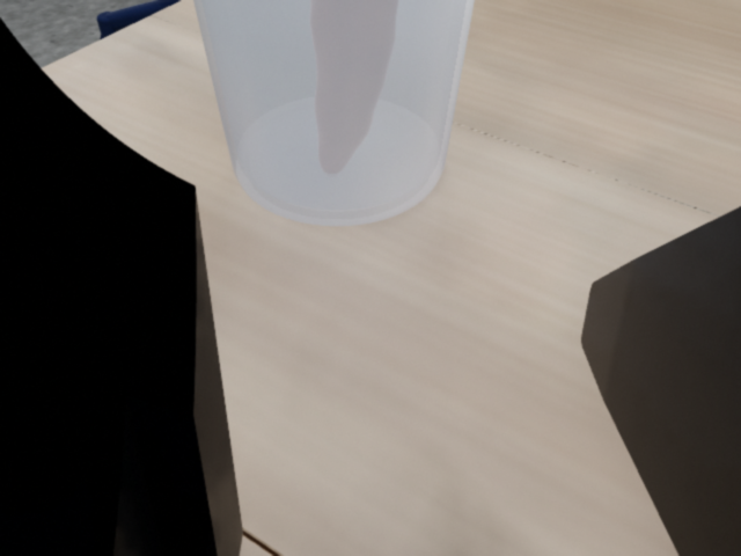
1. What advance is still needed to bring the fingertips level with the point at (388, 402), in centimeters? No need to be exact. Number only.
3
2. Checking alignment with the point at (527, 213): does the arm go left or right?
right
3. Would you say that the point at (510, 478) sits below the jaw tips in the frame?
Yes.
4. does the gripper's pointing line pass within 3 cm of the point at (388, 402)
No.
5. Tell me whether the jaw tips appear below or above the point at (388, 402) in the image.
Above.
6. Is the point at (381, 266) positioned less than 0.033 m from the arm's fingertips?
No.
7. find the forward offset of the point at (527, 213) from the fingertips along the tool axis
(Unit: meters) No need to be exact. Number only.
0.09
